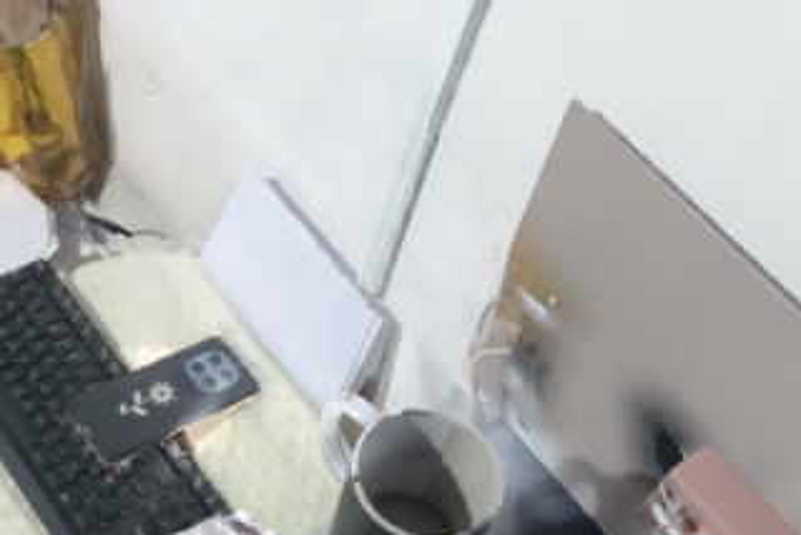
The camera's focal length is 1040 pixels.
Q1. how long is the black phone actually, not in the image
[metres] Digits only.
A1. 0.169

